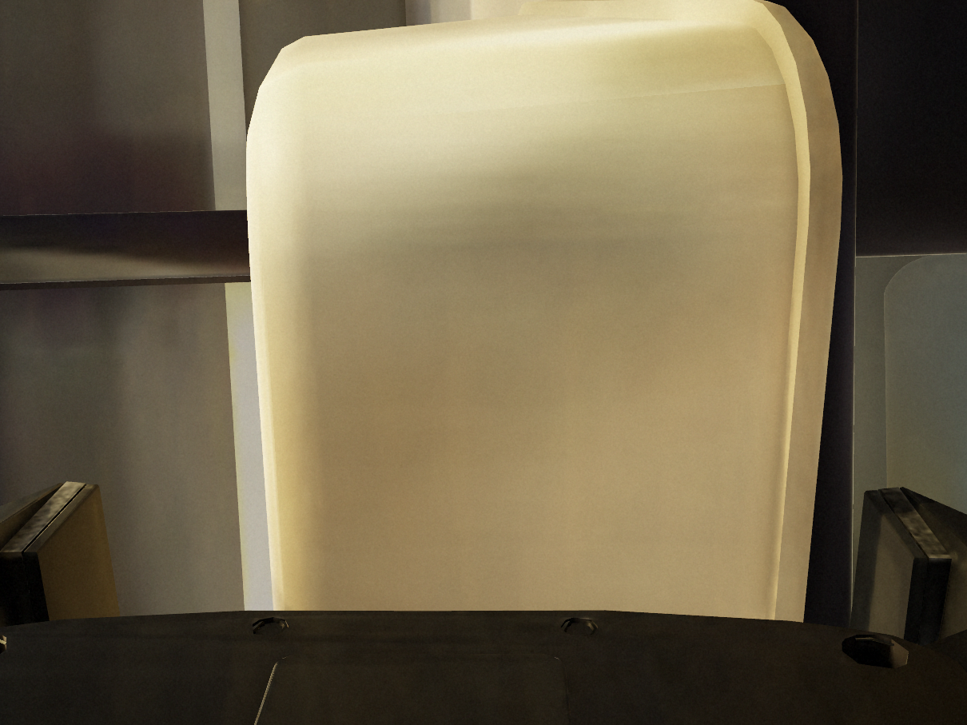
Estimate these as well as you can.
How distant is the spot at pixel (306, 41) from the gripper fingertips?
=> The fingertips are 13.0 cm from the spot at pixel (306, 41).
